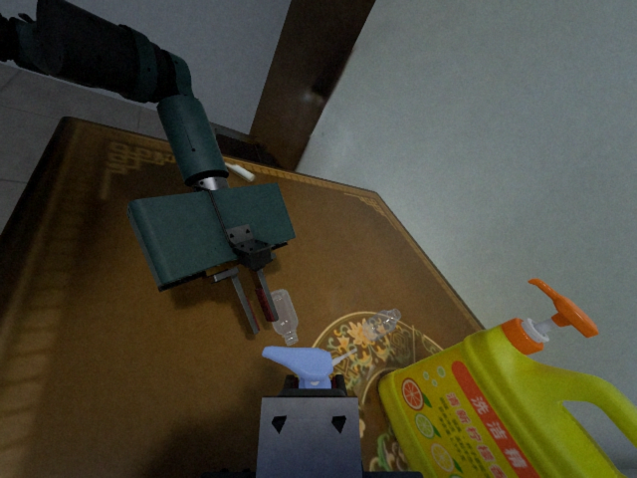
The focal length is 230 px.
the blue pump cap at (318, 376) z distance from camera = 11.5 cm.
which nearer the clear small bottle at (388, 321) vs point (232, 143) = The clear small bottle at (388, 321).
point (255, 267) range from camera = 21.2 cm.
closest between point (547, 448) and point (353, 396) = Point (353, 396).
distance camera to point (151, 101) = 23.5 cm.
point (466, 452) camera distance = 23.1 cm.
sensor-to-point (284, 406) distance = 6.3 cm.
